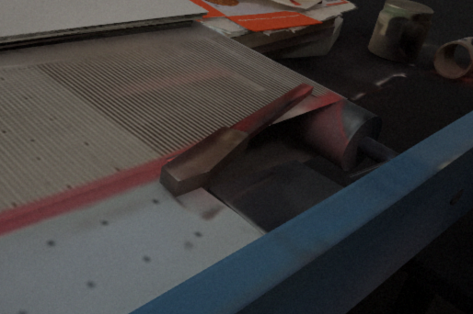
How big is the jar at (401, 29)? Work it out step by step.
Actual size: about 15.3 cm
Edge pixels: (390, 61), (411, 1)
Size in the image = sqrt((411 - 390)^2 + (61 - 1)^2) = 64 px
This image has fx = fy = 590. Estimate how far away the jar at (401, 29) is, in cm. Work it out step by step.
Depth = focal length * actual size / size in the image = 590 * 15.3 / 64 = 141.0 cm
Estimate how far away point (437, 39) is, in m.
1.583
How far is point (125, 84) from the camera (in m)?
0.695
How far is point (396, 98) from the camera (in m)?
1.226
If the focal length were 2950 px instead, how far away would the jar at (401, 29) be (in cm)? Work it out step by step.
Depth = focal length * actual size / size in the image = 2950 * 15.3 / 64 = 705.2 cm
